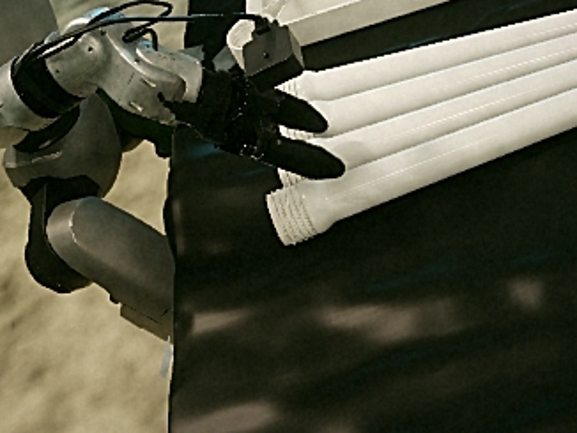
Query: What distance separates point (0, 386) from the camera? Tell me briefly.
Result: About 213.9 cm from the camera.
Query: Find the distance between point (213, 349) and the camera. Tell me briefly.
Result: About 95.7 cm from the camera.
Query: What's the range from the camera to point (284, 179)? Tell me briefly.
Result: Estimated at 101.1 cm.
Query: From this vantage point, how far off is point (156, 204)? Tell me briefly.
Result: About 232.4 cm.
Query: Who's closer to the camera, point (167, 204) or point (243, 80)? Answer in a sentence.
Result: The nearer one is point (243, 80).
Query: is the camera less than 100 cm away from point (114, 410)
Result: No
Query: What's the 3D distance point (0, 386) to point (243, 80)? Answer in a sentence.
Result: My estimate is 141.0 cm.
